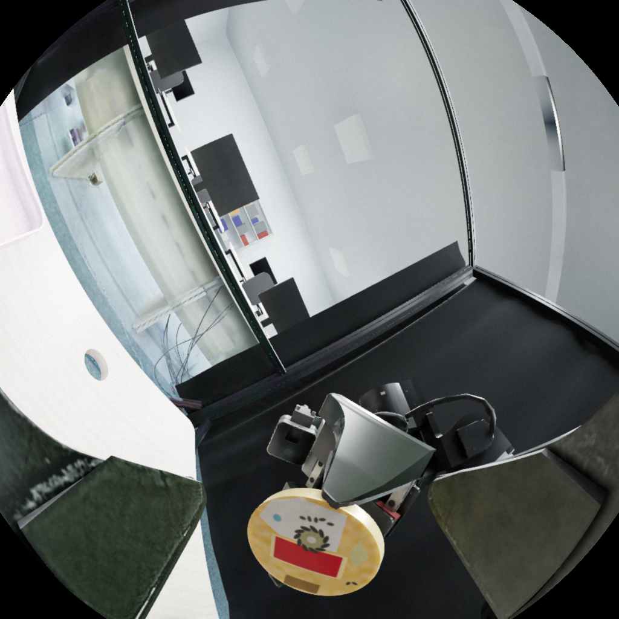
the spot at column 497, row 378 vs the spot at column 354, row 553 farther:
The spot at column 497, row 378
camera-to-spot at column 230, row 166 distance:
152 cm
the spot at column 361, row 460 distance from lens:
12 cm
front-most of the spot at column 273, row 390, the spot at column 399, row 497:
The spot at column 399, row 497
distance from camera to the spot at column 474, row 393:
85 cm
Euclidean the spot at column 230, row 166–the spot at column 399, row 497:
189 cm
